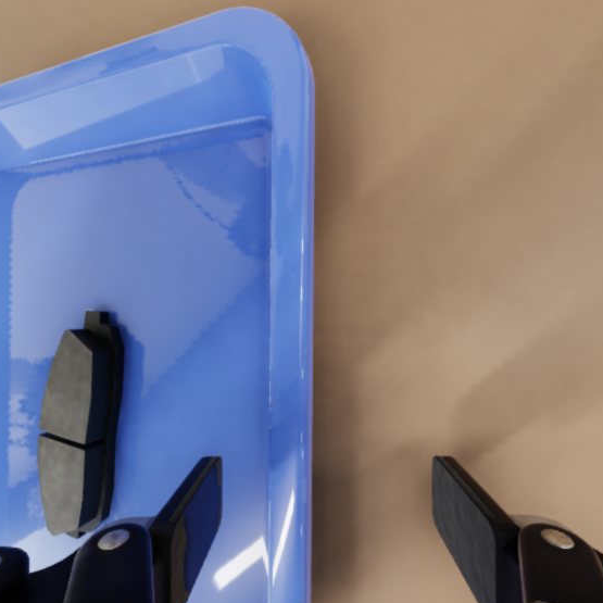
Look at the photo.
The camera is separated from point 60,539 by 17.8 cm.
Measured from the camera, point 484,418 is 10.9 cm away.
From the viewpoint of this photo, point 415,315 is 11.9 cm away.
